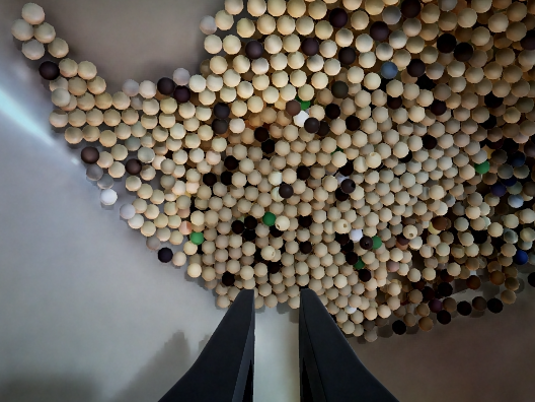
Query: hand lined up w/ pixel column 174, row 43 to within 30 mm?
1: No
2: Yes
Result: 1
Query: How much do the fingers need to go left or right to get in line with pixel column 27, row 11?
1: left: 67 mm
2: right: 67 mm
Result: 1
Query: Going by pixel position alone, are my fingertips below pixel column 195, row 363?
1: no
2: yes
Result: 1
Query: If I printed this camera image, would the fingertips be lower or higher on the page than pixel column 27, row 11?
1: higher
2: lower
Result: 2
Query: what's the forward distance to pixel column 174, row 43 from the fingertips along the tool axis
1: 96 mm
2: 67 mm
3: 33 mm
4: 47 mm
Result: 2
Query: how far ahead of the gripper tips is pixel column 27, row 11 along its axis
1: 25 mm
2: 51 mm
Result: 2
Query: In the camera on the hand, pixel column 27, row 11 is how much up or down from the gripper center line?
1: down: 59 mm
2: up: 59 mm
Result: 2
